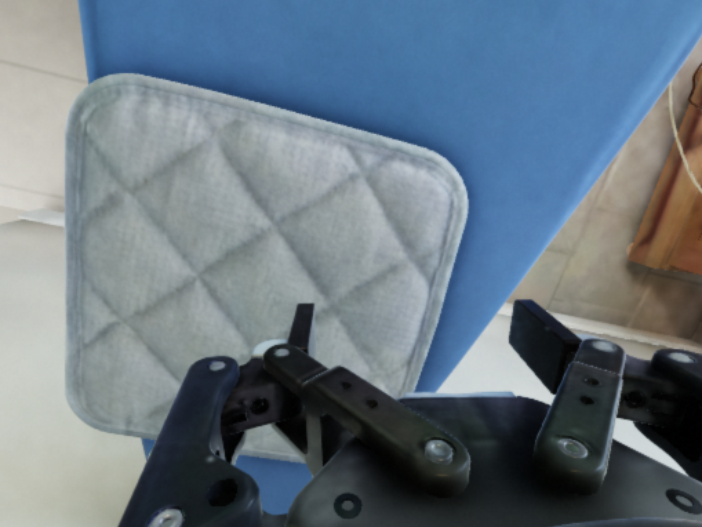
### Farther one, the point at 195,189 or the point at 553,217?
point at 553,217

### If I'm looking through this camera, how far away is the point at 487,283 (inches)? Leave out the unit.
8.7

### Does the gap between the lens and the point at 323,119 exceed 10 inches? Yes or no?
no

### What's the depth of the point at 403,279 in this frame (inches)? Leave out the unit.
8.0

### I'd like the distance from the camera to the point at 117,90. Give it in inches. Leave out the unit.
6.8

### What's the camera depth reading for the point at 26,192 (inches)? Leave out the unit.
39.9

### Between the point at 323,119 and the point at 403,279, what's the distance (inches)? Leave out the unit.
3.7

